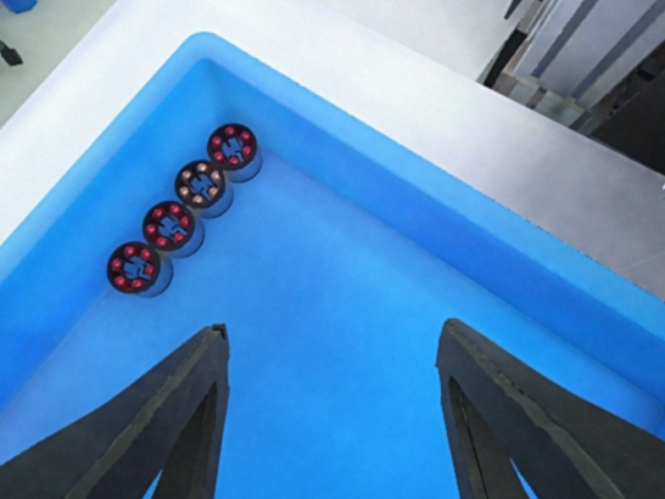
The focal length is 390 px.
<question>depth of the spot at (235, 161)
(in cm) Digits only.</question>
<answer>26.2</answer>
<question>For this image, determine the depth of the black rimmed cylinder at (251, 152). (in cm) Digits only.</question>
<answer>26.4</answer>
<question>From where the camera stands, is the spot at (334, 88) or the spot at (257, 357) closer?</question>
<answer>spot at (257, 357)</answer>
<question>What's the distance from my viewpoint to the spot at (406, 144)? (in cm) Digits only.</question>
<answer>29.5</answer>
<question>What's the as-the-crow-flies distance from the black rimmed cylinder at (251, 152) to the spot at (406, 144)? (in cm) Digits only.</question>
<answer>11.6</answer>
